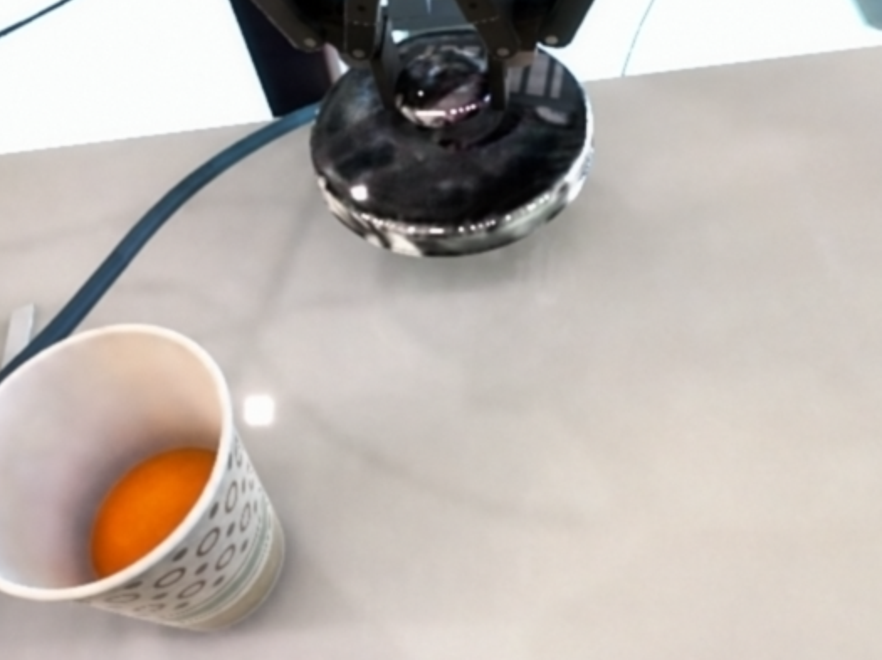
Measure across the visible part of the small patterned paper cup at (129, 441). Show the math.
Physical size ≈ 8.7 cm
Edge pixels: (99, 607), (151, 326)
Size in the image = √((151 - 99)² + (607 - 326)²) = 286 px
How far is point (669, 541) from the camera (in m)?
0.30
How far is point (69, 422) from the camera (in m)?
0.27
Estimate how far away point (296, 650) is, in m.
0.30
